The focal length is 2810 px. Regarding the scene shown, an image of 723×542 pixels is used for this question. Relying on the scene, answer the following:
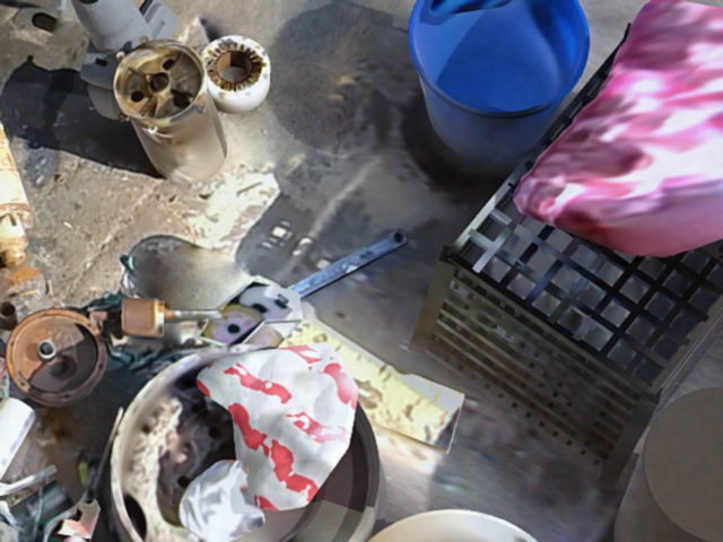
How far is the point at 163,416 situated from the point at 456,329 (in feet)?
1.53

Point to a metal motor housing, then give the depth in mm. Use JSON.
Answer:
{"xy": [179, 97], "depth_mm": 4308}

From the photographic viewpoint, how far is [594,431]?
424.3 centimetres

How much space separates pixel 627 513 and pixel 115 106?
3.373 feet

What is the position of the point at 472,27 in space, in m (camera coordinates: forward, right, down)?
(4.553, 0.180, -0.394)

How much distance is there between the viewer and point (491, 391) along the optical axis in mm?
4360

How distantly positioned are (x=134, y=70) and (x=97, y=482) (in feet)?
2.08

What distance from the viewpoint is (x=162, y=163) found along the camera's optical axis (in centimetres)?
444.2

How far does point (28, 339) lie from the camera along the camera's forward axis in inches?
171.40

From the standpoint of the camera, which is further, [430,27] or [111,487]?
[430,27]

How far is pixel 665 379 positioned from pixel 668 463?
143 millimetres

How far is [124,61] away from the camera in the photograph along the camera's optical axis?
14.168 feet

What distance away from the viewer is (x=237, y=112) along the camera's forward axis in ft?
14.95

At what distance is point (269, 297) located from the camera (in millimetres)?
4414

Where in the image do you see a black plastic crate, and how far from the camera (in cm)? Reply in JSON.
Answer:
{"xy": [454, 325], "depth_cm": 429.0}

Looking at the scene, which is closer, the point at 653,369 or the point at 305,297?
the point at 653,369

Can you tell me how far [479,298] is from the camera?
4175mm

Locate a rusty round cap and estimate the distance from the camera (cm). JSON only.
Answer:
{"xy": [75, 382], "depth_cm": 433.0}

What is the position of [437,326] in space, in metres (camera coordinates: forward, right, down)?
(4.326, 0.117, 0.086)

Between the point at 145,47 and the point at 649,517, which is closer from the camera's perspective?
the point at 649,517
